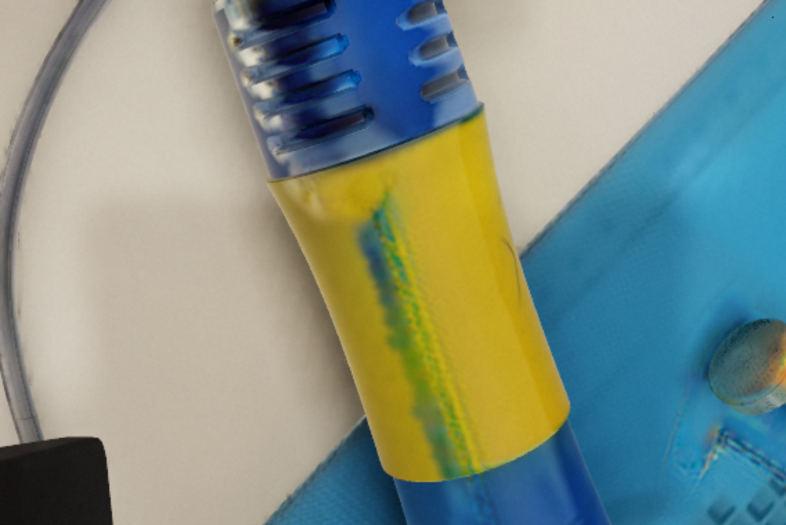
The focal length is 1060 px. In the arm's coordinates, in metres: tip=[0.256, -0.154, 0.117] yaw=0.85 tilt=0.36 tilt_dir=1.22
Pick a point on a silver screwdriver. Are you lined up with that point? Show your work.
Silver screwdriver: at (768, 377)
Spot straight below the gripper: (209, 261)
Offset right in the image ~ 0.111 m
Offset up in the image ~ -0.026 m
Image right, in the arm's axes = (cos(yaw), sin(yaw)) = (cos(0.85), sin(0.85)) = (0.660, 0.751)
Image up, in the arm's axes = (-sin(yaw), cos(yaw)) = (-0.751, 0.660)
Move = offset right * image right + offset up * image up = 0.111 * (0.660, 0.751) + (-0.026) * (-0.751, 0.660) = (0.093, 0.066) m
Goal = tip + move = (0.256, -0.154) + (0.093, 0.066) = (0.349, -0.088) m
Distance to move = sqrt(0.093**2 + 0.066**2) = 0.114 m
Lined up (within 0.02 m)? 0.114 >= 0.02, so no
